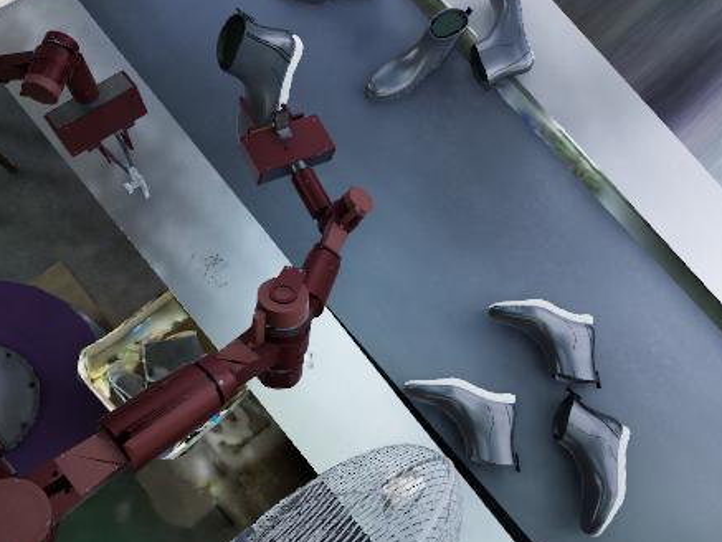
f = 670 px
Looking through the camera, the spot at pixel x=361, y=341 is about one hundred forty centimetres away.
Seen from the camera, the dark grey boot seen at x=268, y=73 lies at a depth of one hundred twenty-two centimetres.
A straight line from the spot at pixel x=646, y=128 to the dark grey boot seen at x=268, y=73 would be ninety-two centimetres long.
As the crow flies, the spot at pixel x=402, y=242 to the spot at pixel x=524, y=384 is forty centimetres.
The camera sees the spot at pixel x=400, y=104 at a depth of one hundred fifty-six centimetres.
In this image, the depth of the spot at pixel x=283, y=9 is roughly one hundred fifty-eight centimetres.
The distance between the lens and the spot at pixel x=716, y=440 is one hundred forty-six centimetres.
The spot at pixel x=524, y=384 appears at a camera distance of one hundred forty-three centimetres.
